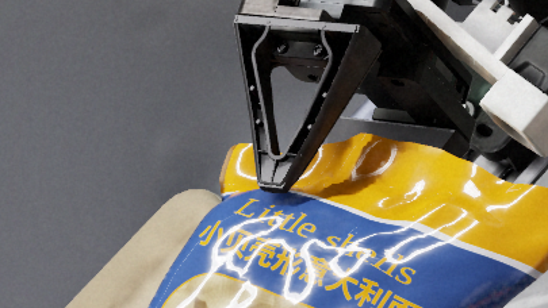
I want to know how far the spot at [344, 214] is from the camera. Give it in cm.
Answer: Approx. 146 centimetres
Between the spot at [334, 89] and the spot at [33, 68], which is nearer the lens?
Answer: The spot at [334, 89]
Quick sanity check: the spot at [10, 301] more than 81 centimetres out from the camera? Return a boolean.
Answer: True
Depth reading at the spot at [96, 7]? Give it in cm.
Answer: Approx. 205 centimetres
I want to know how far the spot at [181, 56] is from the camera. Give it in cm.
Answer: Approx. 200 centimetres
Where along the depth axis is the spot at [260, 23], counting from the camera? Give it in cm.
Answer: Approx. 149 centimetres
